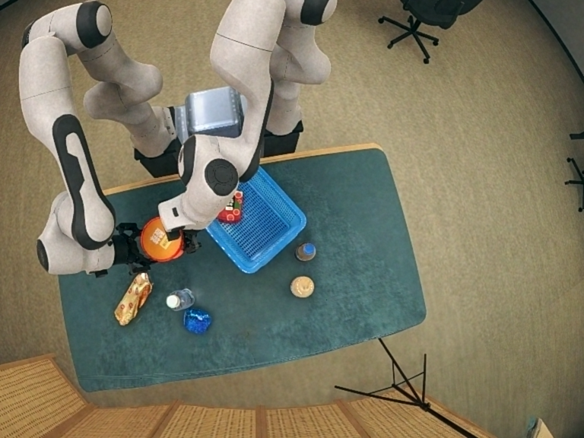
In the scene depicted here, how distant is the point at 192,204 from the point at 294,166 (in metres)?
0.604

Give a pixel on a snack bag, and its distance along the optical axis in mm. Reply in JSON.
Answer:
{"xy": [131, 300], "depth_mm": 889}

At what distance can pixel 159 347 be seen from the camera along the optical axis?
2.976ft

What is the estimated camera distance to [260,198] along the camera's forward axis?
3.479 ft

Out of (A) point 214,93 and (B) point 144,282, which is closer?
(B) point 144,282

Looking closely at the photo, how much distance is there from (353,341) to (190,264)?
0.638m

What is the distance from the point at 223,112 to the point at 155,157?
31.9 cm

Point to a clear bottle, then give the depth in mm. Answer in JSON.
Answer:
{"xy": [183, 296], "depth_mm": 834}

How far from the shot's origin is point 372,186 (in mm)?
1125

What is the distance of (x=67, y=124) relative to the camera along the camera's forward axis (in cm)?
39.1

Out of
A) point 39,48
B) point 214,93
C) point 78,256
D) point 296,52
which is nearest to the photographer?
point 39,48

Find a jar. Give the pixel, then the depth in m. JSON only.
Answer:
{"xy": [301, 287], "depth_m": 0.921}

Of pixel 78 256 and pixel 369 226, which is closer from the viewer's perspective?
pixel 78 256

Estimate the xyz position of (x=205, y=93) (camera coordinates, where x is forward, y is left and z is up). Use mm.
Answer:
(1103, 350, 511)

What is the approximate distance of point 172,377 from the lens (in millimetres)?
889

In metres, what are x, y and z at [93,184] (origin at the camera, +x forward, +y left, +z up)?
(0.456, 0.359, 0.063)

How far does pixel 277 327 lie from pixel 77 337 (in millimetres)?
775

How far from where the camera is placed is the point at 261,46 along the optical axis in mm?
447

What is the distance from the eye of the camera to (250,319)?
96.9cm

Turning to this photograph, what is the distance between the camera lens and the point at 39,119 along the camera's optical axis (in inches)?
14.31

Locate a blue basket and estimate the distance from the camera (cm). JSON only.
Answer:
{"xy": [232, 252], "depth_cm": 90.7}
